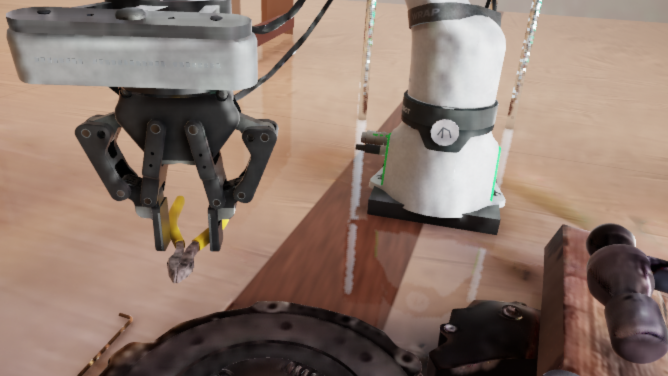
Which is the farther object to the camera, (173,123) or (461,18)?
(461,18)

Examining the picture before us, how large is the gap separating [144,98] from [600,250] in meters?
0.33

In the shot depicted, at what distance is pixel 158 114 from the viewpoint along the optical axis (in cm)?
34.0

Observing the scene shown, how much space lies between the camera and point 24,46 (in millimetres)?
242

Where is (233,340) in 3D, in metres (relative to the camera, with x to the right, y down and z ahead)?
(-0.079, 0.120, 0.391)

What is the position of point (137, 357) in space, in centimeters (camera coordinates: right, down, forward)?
(-14.8, 12.7, 37.1)

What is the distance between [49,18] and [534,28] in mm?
923

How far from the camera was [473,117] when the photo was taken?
0.61 meters

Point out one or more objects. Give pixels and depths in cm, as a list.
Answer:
- yellow handled pliers [176, 271]: 34.8 cm
- ball peen hammer [644, 342]: 28.6 cm
- black bolted block [480, 345]: 41.9 cm

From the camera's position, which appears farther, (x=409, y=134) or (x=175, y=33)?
(x=409, y=134)

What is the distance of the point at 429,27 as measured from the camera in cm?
58.8

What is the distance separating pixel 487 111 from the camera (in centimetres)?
61.7

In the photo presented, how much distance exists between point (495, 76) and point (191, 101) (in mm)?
401

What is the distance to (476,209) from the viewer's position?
0.67m

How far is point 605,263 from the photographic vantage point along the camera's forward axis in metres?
0.34

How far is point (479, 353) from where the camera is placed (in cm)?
41.3

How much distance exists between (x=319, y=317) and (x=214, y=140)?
0.18 metres

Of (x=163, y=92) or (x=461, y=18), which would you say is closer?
(x=163, y=92)
